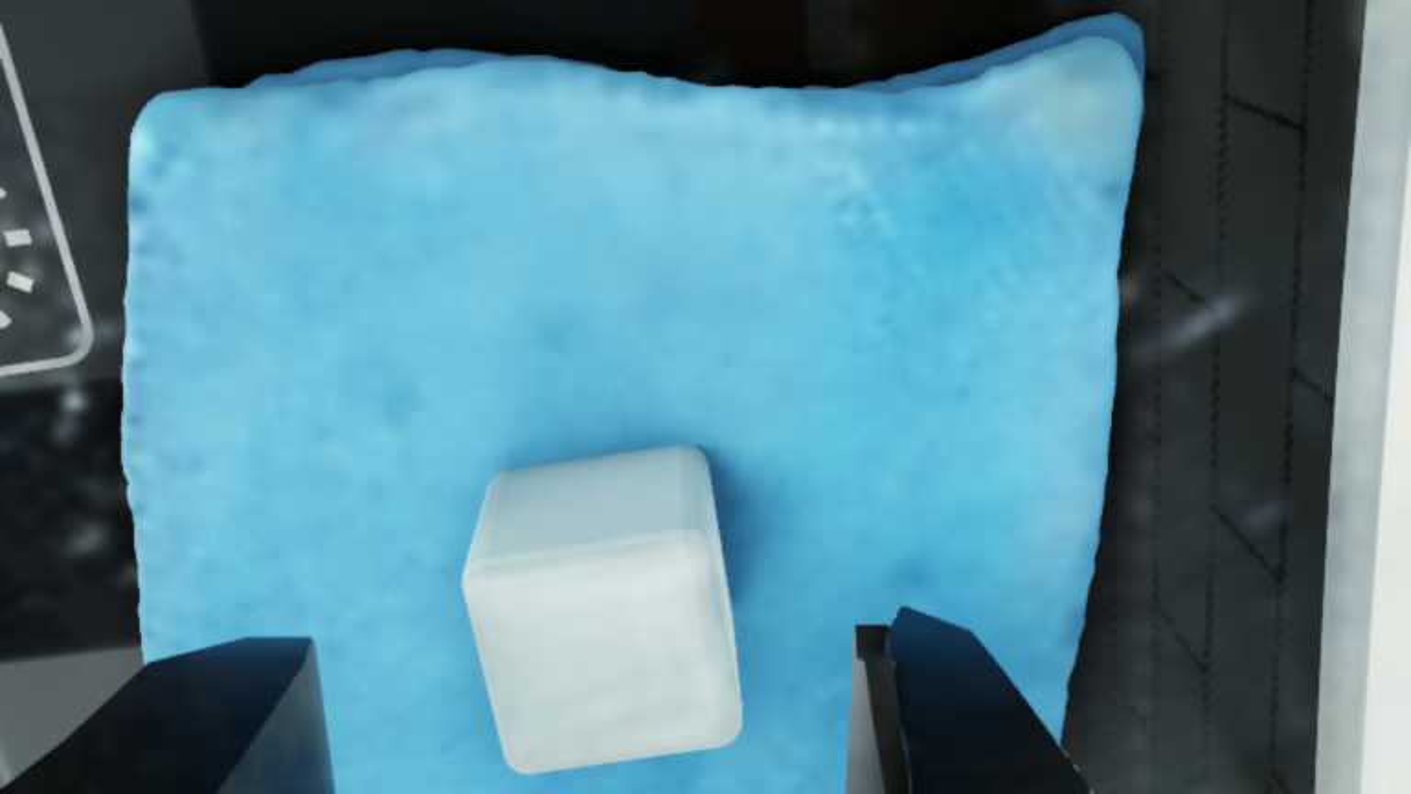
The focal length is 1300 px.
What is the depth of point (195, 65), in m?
0.135
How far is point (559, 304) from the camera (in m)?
0.138
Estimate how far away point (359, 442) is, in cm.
14.3
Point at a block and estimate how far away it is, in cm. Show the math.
Position in the image: (598, 633)
Endpoints: (576, 459), (621, 760)
Size in the image = sqrt((621 - 576)^2 + (760 - 459)^2) = 304 px
Actual size: about 3.2 cm
Distance = focal length * actual size / size in the image = 1300 * 3.2 / 304 = 13.7 cm
